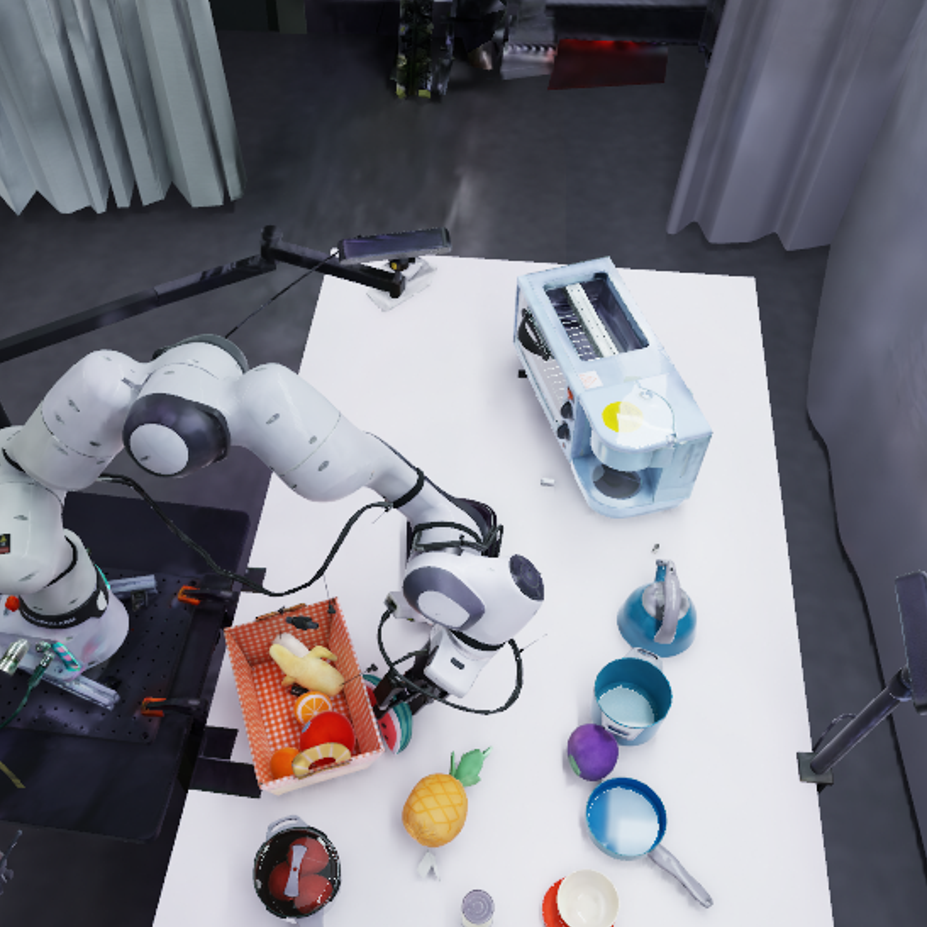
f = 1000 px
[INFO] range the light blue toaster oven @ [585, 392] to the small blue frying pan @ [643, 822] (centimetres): 68
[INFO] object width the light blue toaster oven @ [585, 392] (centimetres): 25
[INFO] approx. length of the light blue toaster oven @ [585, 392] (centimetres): 49
